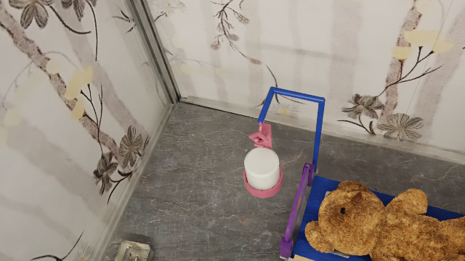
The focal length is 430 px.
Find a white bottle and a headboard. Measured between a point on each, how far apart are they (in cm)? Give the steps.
White bottle: at (255, 163), depth ≈ 78.4 cm
Headboard: at (301, 193), depth ≈ 81.1 cm
Offset across the image ≈ 10.7 cm
Depth offset = 81.1 - 78.4 = 2.7 cm
Total distance = √(offset across the image² + depth offset²) = √(10.7² + 2.7²) = 11.0 cm
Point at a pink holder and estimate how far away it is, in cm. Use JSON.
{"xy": [266, 194], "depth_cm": 82.2}
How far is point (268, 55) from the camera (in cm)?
96.6
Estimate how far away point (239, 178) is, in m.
1.027
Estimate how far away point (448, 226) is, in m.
0.749
